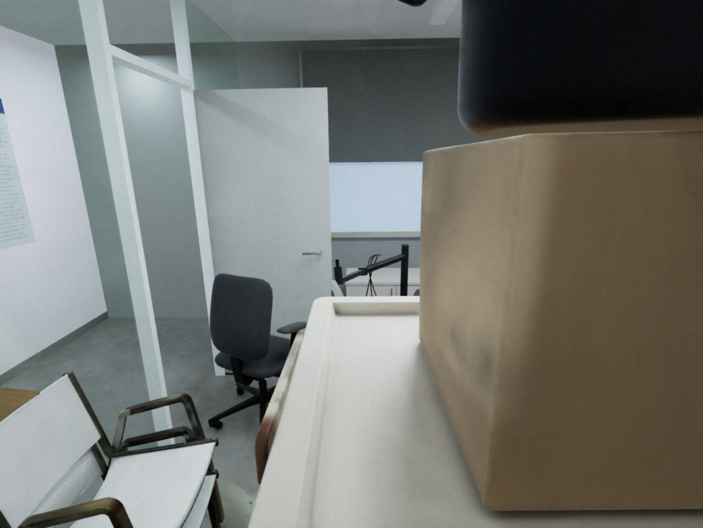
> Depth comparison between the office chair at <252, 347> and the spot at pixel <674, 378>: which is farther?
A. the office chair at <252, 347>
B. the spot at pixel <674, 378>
A
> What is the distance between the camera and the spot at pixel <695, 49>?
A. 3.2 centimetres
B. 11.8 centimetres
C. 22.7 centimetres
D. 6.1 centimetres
B
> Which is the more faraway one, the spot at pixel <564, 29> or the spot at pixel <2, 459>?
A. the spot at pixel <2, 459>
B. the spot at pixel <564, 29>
A
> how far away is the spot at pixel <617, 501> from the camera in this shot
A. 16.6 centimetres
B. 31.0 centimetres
A
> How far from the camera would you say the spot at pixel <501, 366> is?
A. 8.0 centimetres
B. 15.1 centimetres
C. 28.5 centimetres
B
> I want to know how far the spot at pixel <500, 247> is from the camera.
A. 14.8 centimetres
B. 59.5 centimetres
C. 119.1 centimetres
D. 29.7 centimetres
A
